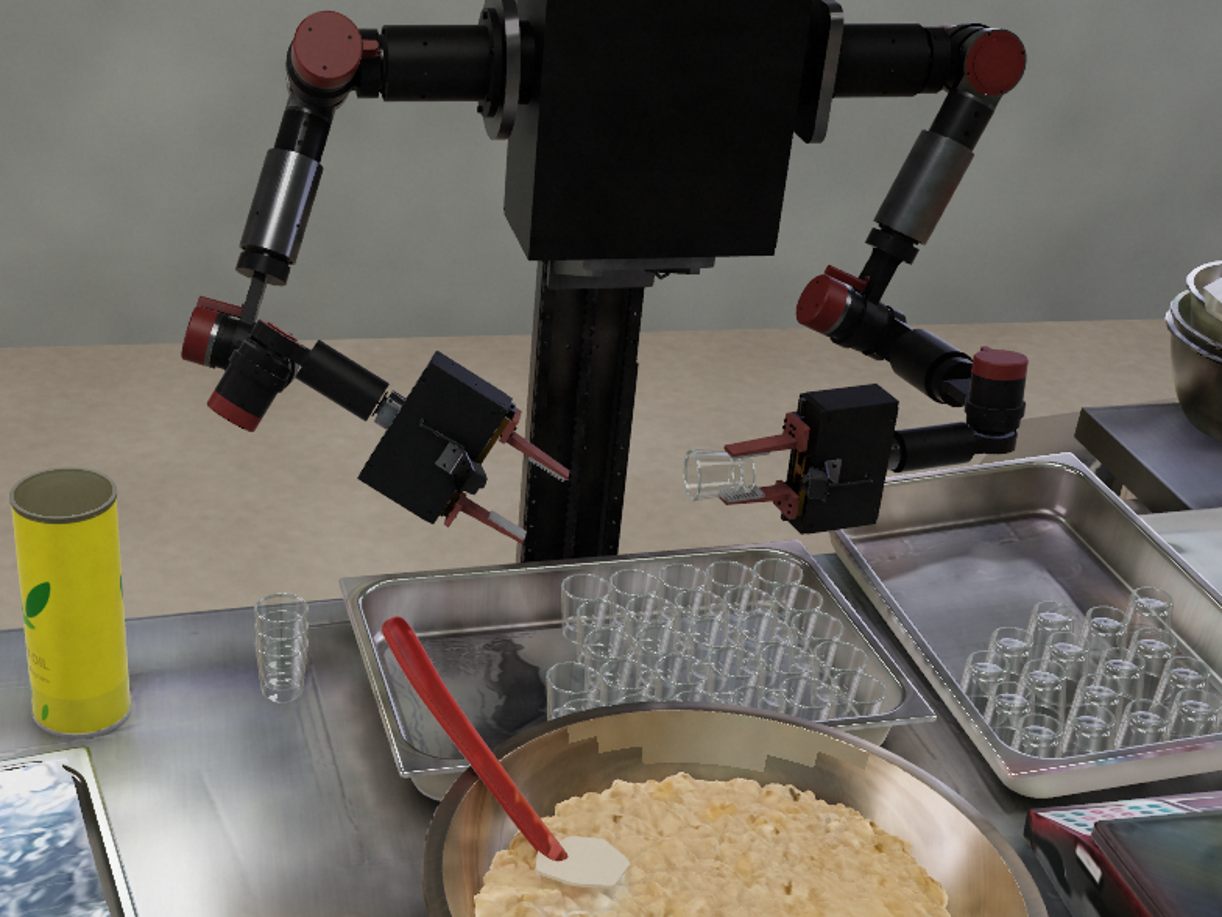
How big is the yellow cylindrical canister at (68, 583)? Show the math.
Physical size ~ 25.7 cm
Opposite edges: (61, 467), (79, 737)
Apparent size = sqrt((79 - 61)**2 + (737 - 467)**2) = 271 px
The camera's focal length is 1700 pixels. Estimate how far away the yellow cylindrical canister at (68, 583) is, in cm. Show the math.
Distance from the camera = focal length * physical size / apparent size = 1700 * 25.7 / 271 = 161.2 cm
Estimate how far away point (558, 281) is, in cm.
218.5
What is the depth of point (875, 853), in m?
1.36
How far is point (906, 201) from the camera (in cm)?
192.4
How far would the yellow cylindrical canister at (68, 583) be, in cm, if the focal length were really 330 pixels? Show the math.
Distance from the camera = focal length * physical size / apparent size = 330 * 25.7 / 271 = 31.3 cm
